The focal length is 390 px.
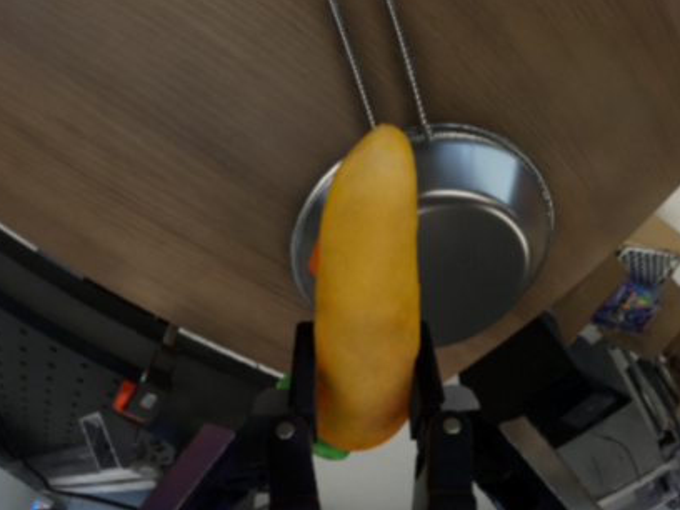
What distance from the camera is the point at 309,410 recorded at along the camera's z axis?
102 mm

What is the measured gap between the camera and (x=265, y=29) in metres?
0.125

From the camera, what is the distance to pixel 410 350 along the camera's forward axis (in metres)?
0.111

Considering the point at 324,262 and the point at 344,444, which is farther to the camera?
the point at 344,444

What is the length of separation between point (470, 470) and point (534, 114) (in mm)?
142

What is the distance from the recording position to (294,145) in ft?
0.508

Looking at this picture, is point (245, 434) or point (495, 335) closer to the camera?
point (245, 434)

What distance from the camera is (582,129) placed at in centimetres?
15.1

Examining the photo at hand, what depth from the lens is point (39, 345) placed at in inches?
8.16

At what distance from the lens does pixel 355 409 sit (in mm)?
112

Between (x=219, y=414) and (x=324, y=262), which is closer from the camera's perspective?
(x=324, y=262)

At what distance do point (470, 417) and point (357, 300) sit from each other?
0.049m

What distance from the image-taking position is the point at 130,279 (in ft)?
0.637

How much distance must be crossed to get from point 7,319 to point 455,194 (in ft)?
0.923

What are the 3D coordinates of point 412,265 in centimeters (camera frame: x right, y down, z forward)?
(2.0, 0.3, 10.3)

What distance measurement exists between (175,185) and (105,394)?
7.28 inches

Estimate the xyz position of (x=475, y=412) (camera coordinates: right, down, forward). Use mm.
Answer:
(40, 46, 102)
